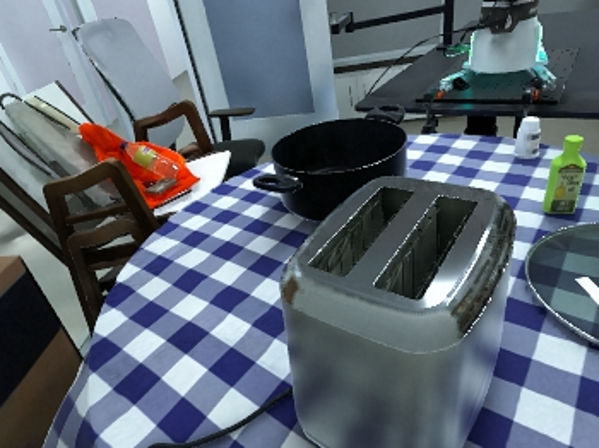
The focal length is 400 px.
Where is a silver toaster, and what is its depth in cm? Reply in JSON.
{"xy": [403, 373], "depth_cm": 26.8}
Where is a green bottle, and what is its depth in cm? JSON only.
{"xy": [567, 176], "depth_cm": 58.2}
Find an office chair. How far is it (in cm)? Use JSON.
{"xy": [136, 72], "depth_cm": 181.9}
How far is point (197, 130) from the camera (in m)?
1.460
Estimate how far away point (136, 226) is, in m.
1.087
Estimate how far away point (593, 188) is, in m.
0.657
